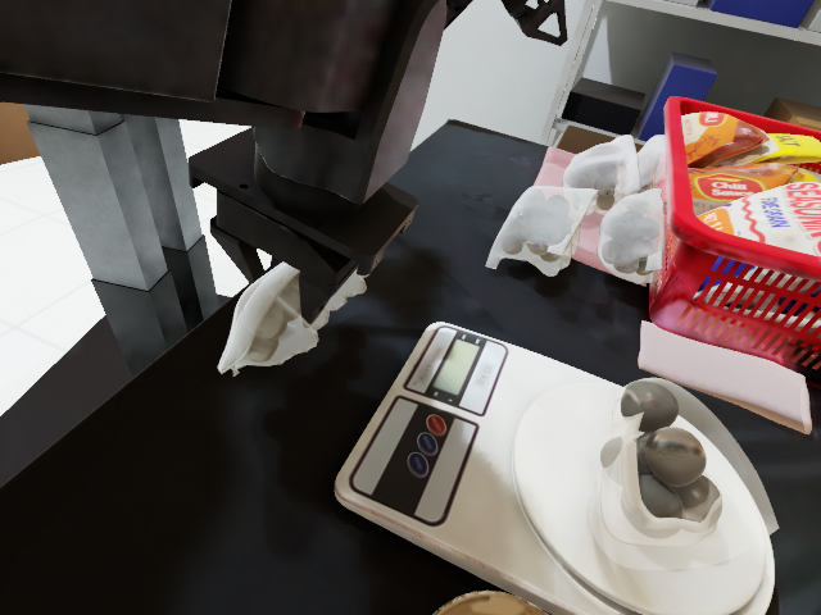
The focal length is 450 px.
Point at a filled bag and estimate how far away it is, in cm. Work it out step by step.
Location: (618, 242)
Edges: (599, 236), (664, 236)
Span in pixels = 664 − 599 = 65 px
Physical span ≈ 6.3 cm
Distance = focal length × physical span / span in pixels = 450 × 6.3 / 65 = 43.6 cm
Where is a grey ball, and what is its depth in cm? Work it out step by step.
Location: (686, 464)
Edges: (655, 475), (695, 435)
Span in pixels = √((695 − 655)² + (475 − 435)²) = 57 px
Physical span ≈ 2.8 cm
Distance = focal length × physical span / span in pixels = 450 × 2.8 / 57 = 22.1 cm
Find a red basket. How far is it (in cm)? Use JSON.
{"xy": [677, 304], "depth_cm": 38.9}
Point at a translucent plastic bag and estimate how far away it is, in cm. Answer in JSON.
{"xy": [618, 487], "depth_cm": 23.0}
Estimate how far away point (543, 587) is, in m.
0.220
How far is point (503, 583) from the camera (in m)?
0.227
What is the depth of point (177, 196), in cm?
60.8
